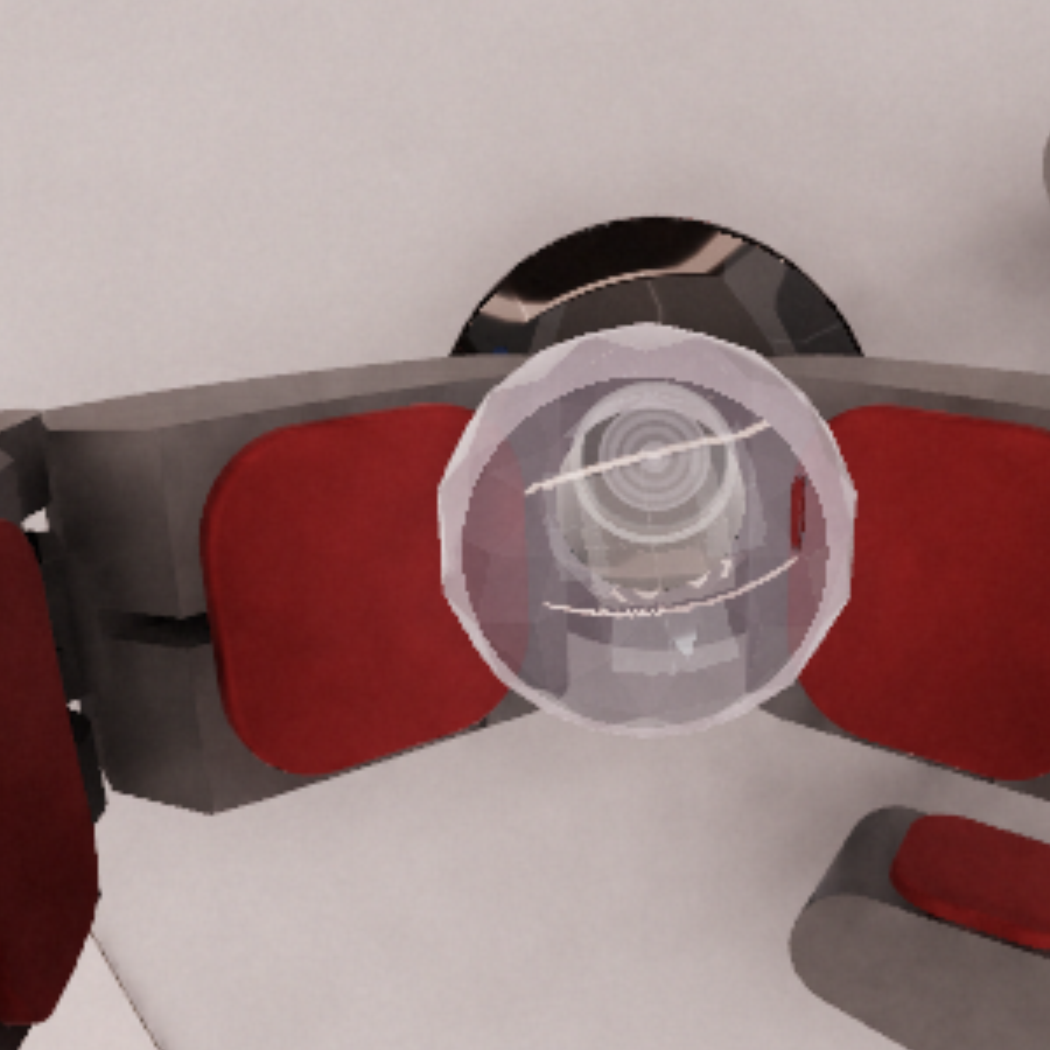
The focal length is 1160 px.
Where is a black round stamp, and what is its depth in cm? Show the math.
Pixel: (698, 467)
Opposite edges: (448, 466), (853, 487)
Apparent size = √((853 − 448)² + (487 − 466)²) = 406 px
Real size ≈ 3.2 cm
Distance from the camera = focal length × real size / apparent size = 1160 × 3.2 / 406 = 9.1 cm
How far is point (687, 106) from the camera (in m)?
0.158
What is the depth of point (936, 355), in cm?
17.7
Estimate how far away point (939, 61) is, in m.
0.158
